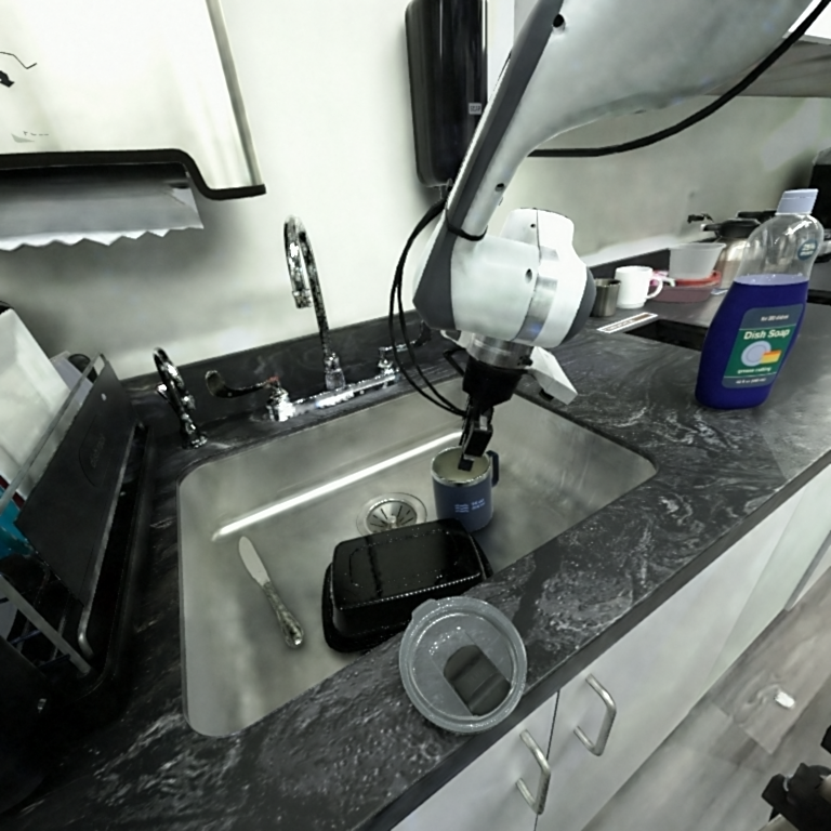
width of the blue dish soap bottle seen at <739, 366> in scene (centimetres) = 10
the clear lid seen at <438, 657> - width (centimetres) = 9
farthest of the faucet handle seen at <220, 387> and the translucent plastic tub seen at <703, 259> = translucent plastic tub
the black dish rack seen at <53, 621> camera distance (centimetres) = 33
